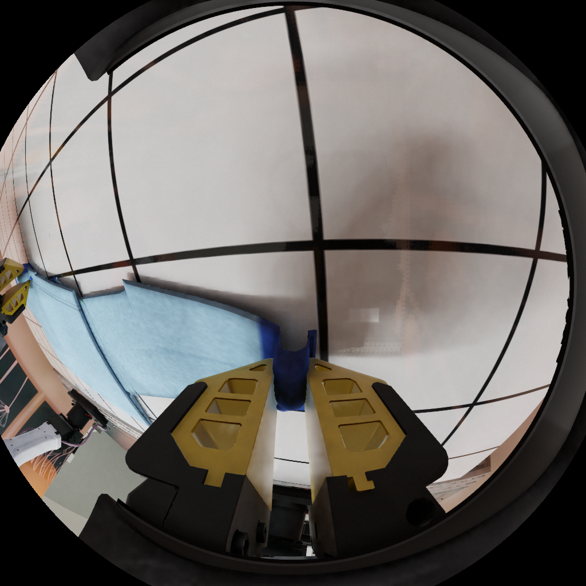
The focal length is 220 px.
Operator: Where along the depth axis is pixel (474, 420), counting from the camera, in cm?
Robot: 10.6cm
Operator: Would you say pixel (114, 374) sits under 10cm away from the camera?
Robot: nope
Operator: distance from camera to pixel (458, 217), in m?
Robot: 0.061m
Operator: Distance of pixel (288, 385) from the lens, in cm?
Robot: 7.1cm
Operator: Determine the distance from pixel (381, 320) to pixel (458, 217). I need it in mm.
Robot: 50mm
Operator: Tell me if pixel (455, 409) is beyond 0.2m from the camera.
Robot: nope
